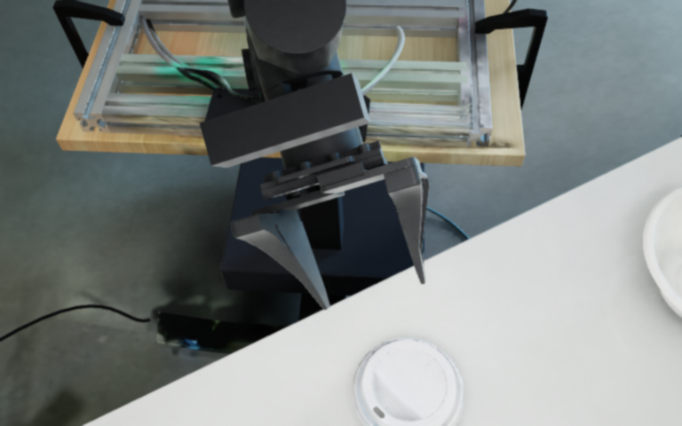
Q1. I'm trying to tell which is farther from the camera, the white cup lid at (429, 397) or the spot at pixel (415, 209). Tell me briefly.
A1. That would be the white cup lid at (429, 397).

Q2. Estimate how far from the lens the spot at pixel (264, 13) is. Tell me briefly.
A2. It's roughly 37.0 cm from the lens.

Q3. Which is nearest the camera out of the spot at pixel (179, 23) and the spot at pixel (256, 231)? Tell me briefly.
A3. The nearer one is the spot at pixel (256, 231).

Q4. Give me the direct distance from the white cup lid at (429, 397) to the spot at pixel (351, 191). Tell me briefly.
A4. Estimated: 103.1 cm.

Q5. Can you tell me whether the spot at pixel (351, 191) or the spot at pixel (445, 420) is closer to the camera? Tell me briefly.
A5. The nearer one is the spot at pixel (445, 420).

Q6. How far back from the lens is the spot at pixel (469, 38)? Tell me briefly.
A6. Roughly 90.9 cm from the viewpoint.

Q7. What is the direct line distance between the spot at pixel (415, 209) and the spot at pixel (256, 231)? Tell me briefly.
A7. roughly 10.4 cm

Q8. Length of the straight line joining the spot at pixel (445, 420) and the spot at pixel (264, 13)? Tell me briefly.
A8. Somewhere around 34.1 cm.

